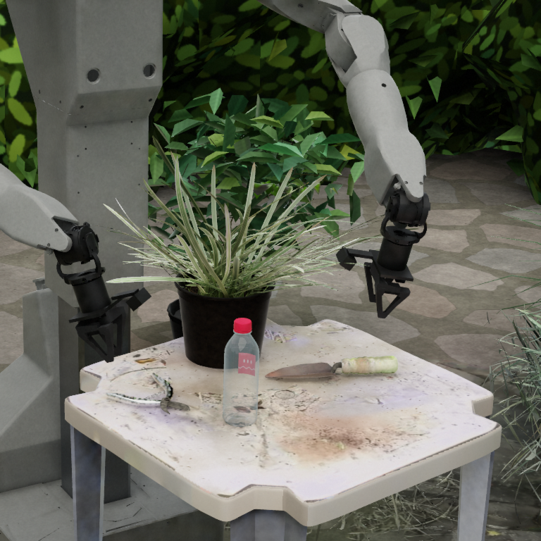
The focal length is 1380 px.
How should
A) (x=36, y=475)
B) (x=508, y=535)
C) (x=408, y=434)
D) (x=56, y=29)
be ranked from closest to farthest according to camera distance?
(x=408, y=434)
(x=56, y=29)
(x=36, y=475)
(x=508, y=535)

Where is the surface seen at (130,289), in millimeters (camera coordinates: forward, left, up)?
(2918, 295, -39)

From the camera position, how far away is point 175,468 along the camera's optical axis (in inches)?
91.87

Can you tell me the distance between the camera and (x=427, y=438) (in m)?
2.470

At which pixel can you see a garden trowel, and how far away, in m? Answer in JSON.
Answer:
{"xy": [369, 363], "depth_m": 2.704}

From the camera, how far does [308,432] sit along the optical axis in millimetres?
2478

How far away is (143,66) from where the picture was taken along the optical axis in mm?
2705

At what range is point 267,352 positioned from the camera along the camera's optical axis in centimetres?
281.1

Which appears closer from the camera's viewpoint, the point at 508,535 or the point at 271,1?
the point at 271,1

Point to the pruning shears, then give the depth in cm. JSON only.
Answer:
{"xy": [125, 399], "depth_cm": 255.5}

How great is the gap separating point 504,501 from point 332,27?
147.5 centimetres

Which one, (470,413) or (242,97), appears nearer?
(470,413)

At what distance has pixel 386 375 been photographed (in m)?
2.722

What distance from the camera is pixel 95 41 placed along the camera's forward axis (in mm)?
2635

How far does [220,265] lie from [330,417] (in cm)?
34.7

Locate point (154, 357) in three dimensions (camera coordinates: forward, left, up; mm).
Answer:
(2768, 232, -174)

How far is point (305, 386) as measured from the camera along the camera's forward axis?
2662 mm

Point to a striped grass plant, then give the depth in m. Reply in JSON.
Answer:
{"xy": [232, 295], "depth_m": 2.703}

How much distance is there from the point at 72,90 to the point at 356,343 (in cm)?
77.7

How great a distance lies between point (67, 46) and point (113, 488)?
39.62 inches

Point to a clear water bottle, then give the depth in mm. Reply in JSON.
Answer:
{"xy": [241, 380], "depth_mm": 2449}
